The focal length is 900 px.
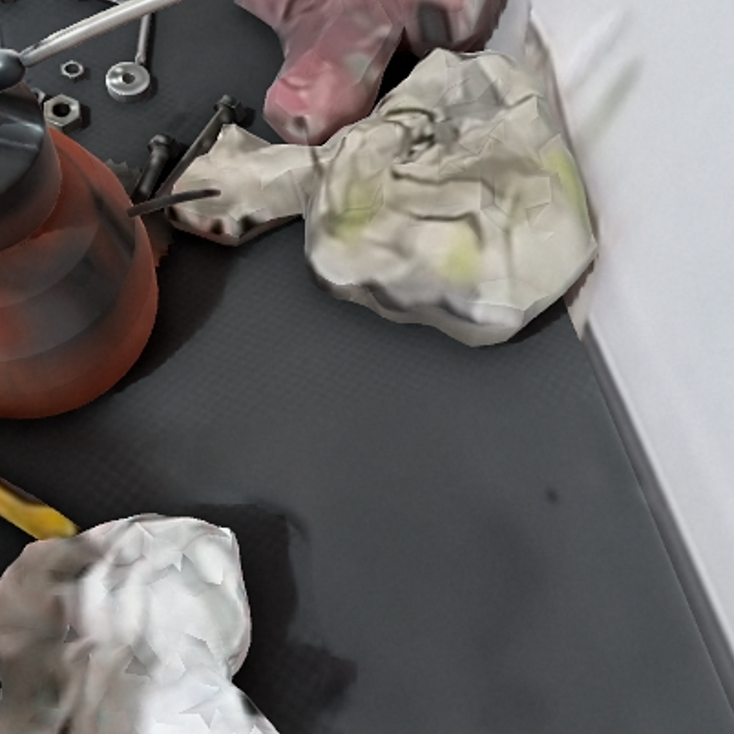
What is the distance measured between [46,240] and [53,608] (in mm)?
107

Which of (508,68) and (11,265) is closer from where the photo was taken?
(11,265)

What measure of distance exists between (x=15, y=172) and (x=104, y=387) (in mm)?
110

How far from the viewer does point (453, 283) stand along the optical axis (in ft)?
1.055

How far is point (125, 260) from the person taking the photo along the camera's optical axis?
0.915 feet

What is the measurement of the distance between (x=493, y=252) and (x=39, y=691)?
200mm

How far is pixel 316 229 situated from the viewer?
34.0 cm

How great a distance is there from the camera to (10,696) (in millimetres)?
256

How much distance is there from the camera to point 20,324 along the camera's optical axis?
257 mm

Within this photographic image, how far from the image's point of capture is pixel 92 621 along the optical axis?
0.255m

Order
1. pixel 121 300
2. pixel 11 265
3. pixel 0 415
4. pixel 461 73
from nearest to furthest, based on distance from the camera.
pixel 11 265 → pixel 121 300 → pixel 0 415 → pixel 461 73

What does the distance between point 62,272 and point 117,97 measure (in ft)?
0.499

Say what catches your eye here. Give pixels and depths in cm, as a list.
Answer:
- orange oil can (95,316): 27.4 cm
- cream dirty rag (459,157): 33.3 cm
- white crumpled tissue (148,661): 24.9 cm

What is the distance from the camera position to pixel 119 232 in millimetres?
275

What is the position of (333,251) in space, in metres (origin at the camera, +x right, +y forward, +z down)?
(-0.013, 0.335, -0.044)

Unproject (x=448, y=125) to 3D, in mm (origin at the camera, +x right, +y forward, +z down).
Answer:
(32, 352, -96)

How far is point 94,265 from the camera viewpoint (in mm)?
264

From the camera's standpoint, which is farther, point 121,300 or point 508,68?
point 508,68
